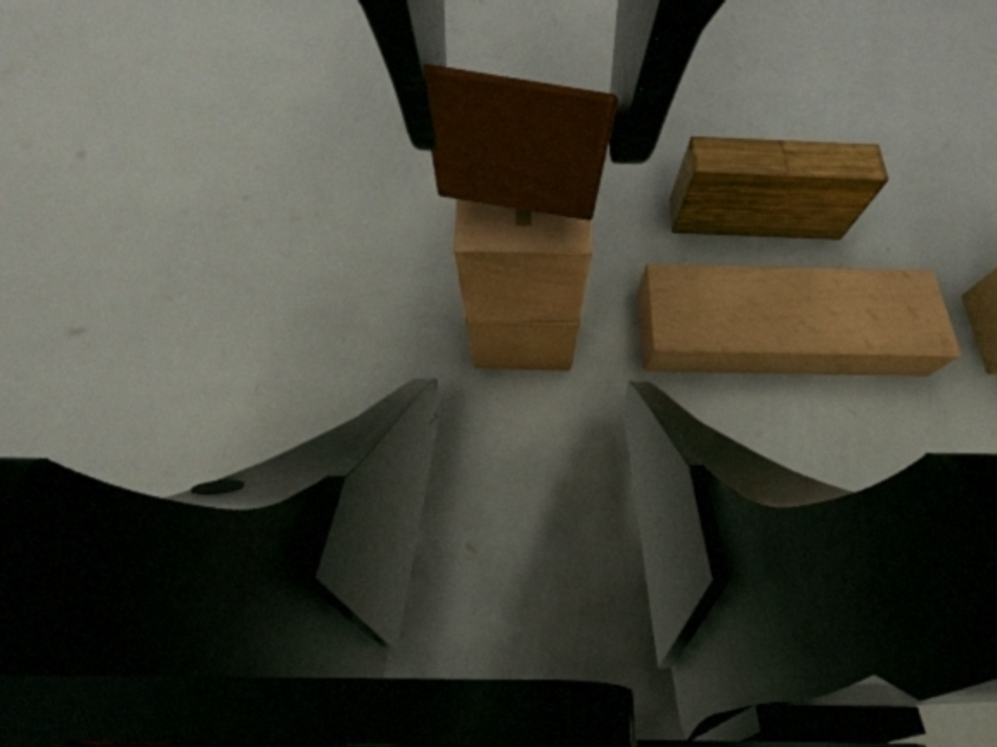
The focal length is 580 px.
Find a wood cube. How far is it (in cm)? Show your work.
Position in the image: (523, 343)
Opposite edges: (469, 344), (575, 345)
Apparent span = √((575 − 469)² + (345 − 344)²) = 106 px
Physical span ≈ 3.0 cm
Distance = focal length × physical span / apparent span = 580 × 3.0 / 106 = 16.4 cm
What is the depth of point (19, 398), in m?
0.17
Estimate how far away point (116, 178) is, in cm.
20.4
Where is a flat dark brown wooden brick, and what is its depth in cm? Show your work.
Position in the image: (779, 172)
Opposite edges: (675, 184), (879, 192)
Apparent span = √((879 − 675)² + (192 − 184)²) = 204 px
Physical span ≈ 6.2 cm
Distance = focal length × physical span / apparent span = 580 × 6.2 / 204 = 17.6 cm
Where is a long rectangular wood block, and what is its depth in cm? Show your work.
Position in the image: (778, 310)
Opposite edges: (639, 317), (950, 323)
Apparent span = √((950 − 639)² + (323 − 317)²) = 311 px
Physical span ≈ 9.2 cm
Distance = focal length × physical span / apparent span = 580 × 9.2 / 311 = 17.2 cm
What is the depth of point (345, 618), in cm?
9.7
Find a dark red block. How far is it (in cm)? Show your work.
Position in the image: (559, 135)
Opposite edges: (434, 130), (605, 158)
Apparent span = √((605 − 434)² + (158 − 130)²) = 173 px
Physical span ≈ 2.8 cm
Distance = focal length × physical span / apparent span = 580 × 2.8 / 173 = 9.4 cm
